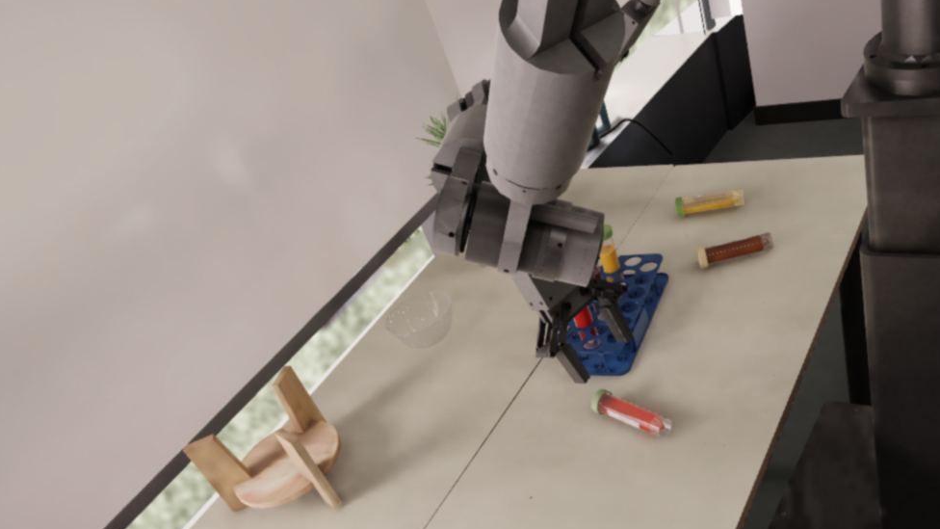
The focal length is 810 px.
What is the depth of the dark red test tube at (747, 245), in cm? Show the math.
Real span ≈ 10.5 cm
Edge pixels: (706, 256), (772, 240)
Span in pixels = √((772 - 706)² + (256 - 240)²) = 68 px
Distance from the camera = focal length · real span / span in pixels = 810 · 10.5 / 68 = 125.1 cm
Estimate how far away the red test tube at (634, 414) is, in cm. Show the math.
Real span ≈ 10.7 cm
Edge pixels: (600, 400), (670, 430)
Span in pixels = √((670 - 600)² + (430 - 400)²) = 76 px
Distance from the camera = focal length · real span / span in pixels = 810 · 10.7 / 76 = 114.0 cm
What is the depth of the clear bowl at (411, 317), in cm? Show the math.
Real span ≈ 11.3 cm
Edge pixels: (392, 336), (451, 306)
Span in pixels = √((451 - 392)² + (336 - 306)²) = 66 px
Distance from the camera = focal length · real span / span in pixels = 810 · 11.3 / 66 = 138.7 cm
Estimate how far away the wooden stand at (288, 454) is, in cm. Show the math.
Real span ≈ 19.1 cm
Edge pixels: (227, 503), (328, 423)
Span in pixels = √((328 - 227)² + (503 - 423)²) = 129 px
Distance from the camera = focal length · real span / span in pixels = 810 · 19.1 / 129 = 119.9 cm
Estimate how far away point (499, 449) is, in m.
1.15
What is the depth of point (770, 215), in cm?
138.5
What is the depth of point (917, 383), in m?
0.94
